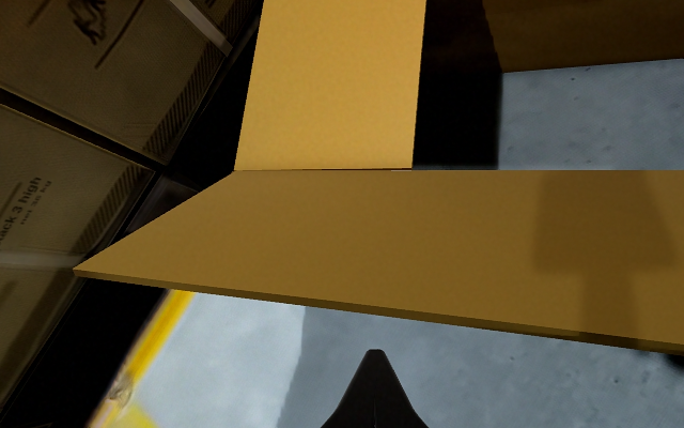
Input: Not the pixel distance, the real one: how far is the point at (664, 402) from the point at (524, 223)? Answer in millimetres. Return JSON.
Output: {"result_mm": 430}
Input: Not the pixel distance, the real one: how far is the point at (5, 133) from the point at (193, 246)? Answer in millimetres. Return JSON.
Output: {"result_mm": 341}
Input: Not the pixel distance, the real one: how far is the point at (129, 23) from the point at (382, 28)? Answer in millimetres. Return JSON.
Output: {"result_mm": 302}
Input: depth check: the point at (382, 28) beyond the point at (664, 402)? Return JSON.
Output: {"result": false}
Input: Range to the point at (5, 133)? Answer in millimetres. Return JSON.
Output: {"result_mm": 392}
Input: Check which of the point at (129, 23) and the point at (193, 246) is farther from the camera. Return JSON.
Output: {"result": "point at (129, 23)"}
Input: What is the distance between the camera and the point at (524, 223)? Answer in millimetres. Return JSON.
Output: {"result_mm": 173}
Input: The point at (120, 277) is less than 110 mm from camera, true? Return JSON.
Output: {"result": false}
